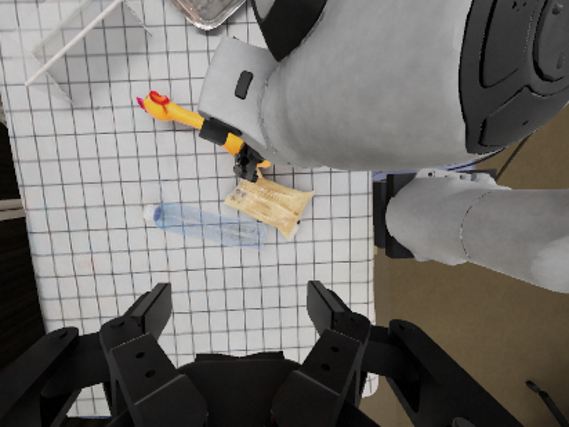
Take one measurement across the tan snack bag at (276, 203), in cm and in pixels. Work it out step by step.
Physical span ≈ 14.2 cm
Edges: (238, 184), (302, 216)
Span in pixels = √((302 - 238)² + (216 - 184)²) = 72 px
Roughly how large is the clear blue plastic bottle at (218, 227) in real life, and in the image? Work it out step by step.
Physical span ≈ 20.6 cm
Edges: (153, 213), (265, 238)
Span in pixels = √((265 - 153)² + (238 - 213)²) = 115 px
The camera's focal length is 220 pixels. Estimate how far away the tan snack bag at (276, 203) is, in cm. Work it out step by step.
Distance from the camera = focal length × physical span / span in pixels = 220 × 14.2 / 72 = 43.4 cm
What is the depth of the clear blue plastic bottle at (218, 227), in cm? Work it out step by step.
Distance from the camera = focal length × physical span / span in pixels = 220 × 20.6 / 115 = 39.4 cm
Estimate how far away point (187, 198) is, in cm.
44.0
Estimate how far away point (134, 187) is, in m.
0.43
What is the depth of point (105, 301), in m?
0.46
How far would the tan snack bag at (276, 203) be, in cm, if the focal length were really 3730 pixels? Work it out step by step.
Distance from the camera = focal length × physical span / span in pixels = 3730 × 14.2 / 72 = 735.6 cm
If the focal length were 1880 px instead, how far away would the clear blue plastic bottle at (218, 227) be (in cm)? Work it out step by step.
Distance from the camera = focal length × physical span / span in pixels = 1880 × 20.6 / 115 = 336.8 cm
